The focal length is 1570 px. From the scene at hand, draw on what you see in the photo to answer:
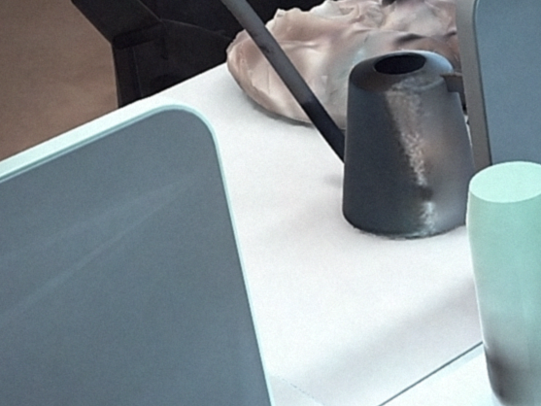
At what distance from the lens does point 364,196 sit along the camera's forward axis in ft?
5.041

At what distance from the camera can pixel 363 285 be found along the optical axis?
1.473m

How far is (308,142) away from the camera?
5.774 ft

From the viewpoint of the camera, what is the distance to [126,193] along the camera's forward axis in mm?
1076

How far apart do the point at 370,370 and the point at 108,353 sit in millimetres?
317

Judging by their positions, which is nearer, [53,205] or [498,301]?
[53,205]

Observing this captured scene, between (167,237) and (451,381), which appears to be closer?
(167,237)

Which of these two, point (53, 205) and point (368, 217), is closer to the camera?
point (53, 205)

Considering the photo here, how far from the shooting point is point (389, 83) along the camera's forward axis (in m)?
1.482

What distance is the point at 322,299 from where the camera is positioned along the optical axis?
1464 millimetres

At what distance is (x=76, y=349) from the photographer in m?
1.089

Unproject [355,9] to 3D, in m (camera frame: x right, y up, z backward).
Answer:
(0.103, 0.237, -1.918)

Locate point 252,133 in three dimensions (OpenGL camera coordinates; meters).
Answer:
(-0.021, 0.080, -1.806)

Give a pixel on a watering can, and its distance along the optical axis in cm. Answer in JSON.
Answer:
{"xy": [418, 119], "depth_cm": 148.1}

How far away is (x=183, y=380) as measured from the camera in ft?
3.785

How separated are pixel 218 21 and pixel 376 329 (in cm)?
132.8

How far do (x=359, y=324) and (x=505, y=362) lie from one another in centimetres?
27.3

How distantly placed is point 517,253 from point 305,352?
1.102 ft
